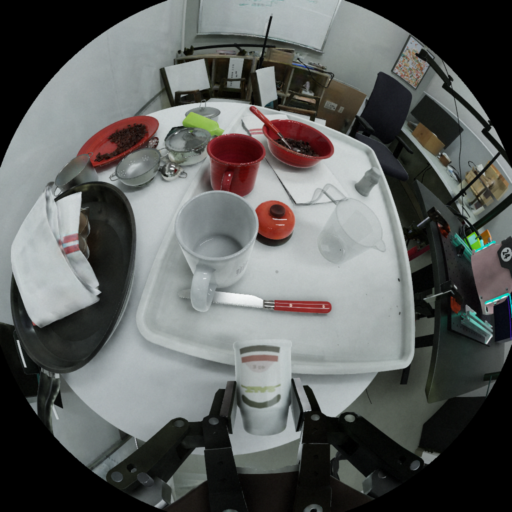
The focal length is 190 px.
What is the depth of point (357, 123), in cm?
96.5
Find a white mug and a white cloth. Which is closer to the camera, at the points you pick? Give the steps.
White mug: at (210, 247), depth ≈ 25.8 cm
White cloth: at (66, 287), depth ≈ 15.8 cm
Depths: 15.8 < 25.8
Answer: white cloth
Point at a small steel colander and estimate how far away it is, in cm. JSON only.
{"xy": [137, 173], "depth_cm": 30.1}
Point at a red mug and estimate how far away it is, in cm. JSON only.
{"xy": [240, 174], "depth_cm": 25.6}
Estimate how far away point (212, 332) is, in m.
0.22
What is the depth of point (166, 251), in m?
0.23
